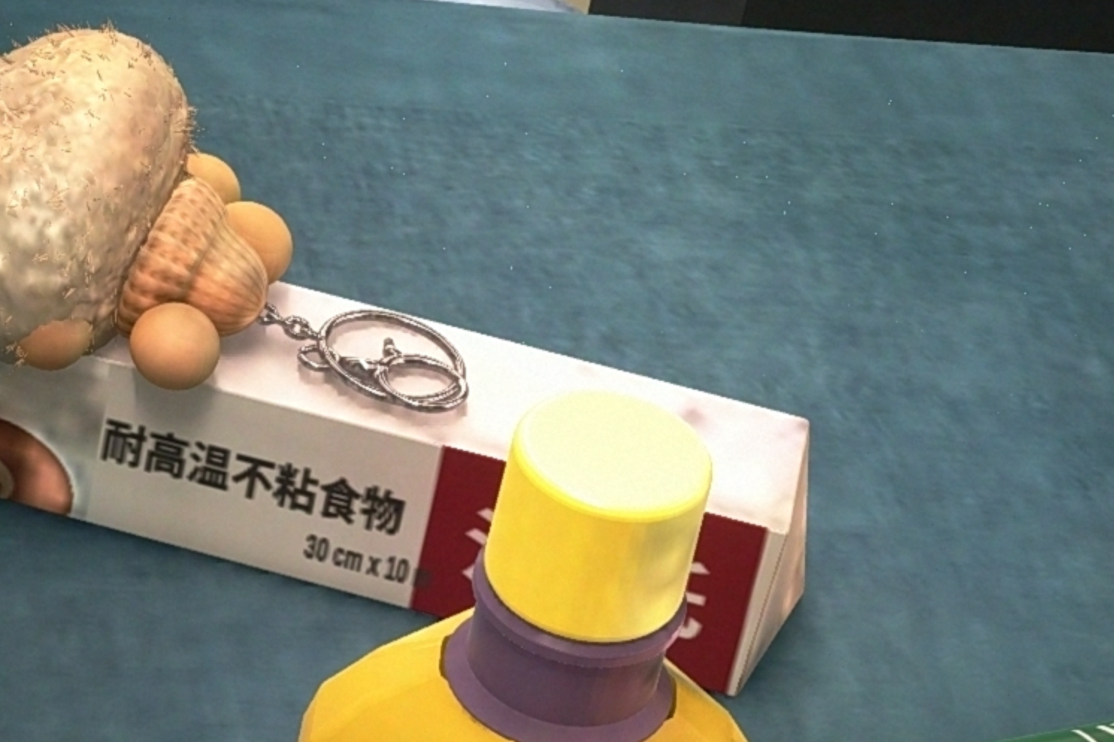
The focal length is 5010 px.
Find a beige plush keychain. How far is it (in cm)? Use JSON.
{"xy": [0, 164], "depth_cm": 96.9}
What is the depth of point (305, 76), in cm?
116.1
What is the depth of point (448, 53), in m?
1.179
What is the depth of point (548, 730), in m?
0.729
